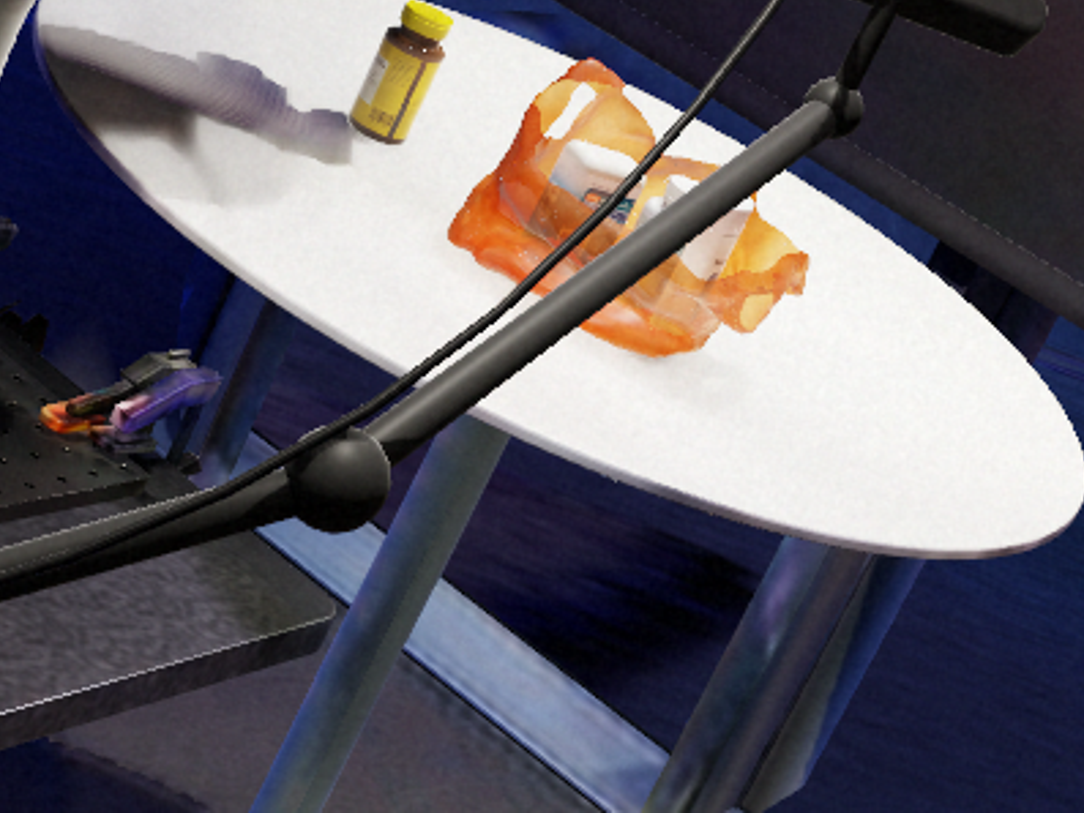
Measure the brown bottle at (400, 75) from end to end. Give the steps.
Real size ≈ 9.1 cm
Endpoints: (371, 138), (420, 33)
Size in the image = √((420 − 371)² + (138 − 33)²) = 116 px
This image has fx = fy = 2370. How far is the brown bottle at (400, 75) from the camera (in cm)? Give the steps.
Distance = focal length × real size ÷ size in the image = 2370 × 9.1 ÷ 116 = 185.9 cm
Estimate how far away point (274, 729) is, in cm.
296.8
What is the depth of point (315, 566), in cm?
336.2
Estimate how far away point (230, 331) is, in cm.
347.0
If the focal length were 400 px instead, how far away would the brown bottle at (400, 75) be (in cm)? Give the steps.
Distance = focal length × real size ÷ size in the image = 400 × 9.1 ÷ 116 = 31.4 cm
